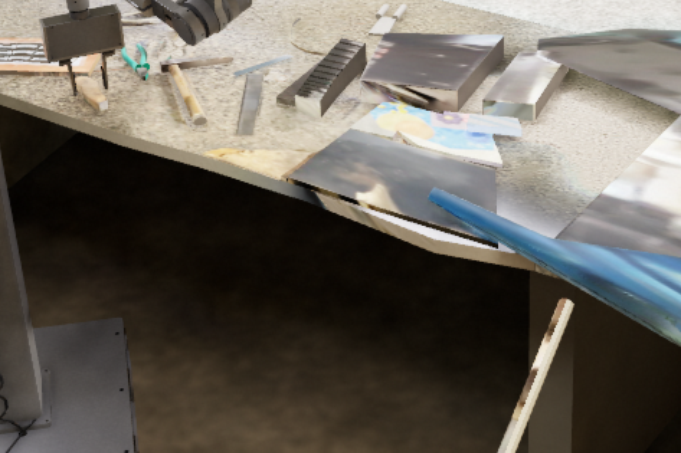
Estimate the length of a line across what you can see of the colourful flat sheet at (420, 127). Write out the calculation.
Real size ~ 28.3 cm
Edges: (363, 116), (495, 142)
Size in the image = sqrt((495 - 363)**2 + (142 - 116)**2) = 135 px
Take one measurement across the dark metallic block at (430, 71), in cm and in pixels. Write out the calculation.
Real size ~ 26.6 cm
Edges: (364, 70), (489, 73)
Size in the image = sqrt((489 - 364)**2 + (73 - 70)**2) = 125 px
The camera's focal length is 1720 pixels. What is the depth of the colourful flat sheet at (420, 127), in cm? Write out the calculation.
Depth = focal length * real size / size in the image = 1720 * 28.3 / 135 = 360.6 cm
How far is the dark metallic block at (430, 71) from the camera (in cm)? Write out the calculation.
Depth = focal length * real size / size in the image = 1720 * 26.6 / 125 = 366.0 cm
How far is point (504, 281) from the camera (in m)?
4.527
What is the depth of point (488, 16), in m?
3.827
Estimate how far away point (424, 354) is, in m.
4.289
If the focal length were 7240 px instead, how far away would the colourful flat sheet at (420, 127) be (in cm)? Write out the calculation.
Depth = focal length * real size / size in the image = 7240 * 28.3 / 135 = 1517.7 cm
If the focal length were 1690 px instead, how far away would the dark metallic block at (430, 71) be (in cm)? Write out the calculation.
Depth = focal length * real size / size in the image = 1690 * 26.6 / 125 = 359.6 cm
